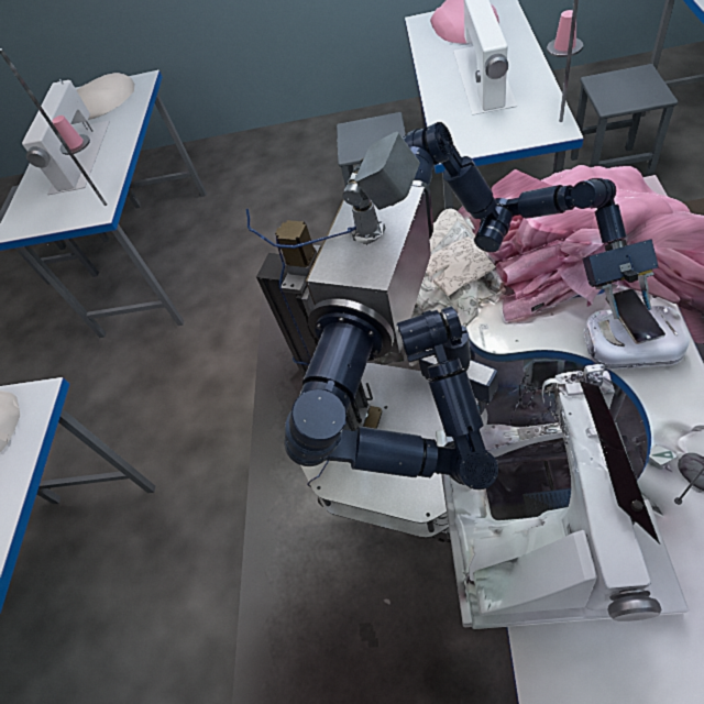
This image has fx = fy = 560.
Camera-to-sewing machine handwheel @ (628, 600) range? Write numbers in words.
ninety-six centimetres

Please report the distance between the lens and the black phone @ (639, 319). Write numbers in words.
one hundred forty-one centimetres

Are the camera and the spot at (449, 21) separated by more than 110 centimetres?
yes

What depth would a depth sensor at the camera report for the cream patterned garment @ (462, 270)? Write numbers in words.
one hundred seventy-one centimetres

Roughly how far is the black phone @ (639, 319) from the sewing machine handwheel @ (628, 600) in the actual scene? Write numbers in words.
seventy-one centimetres

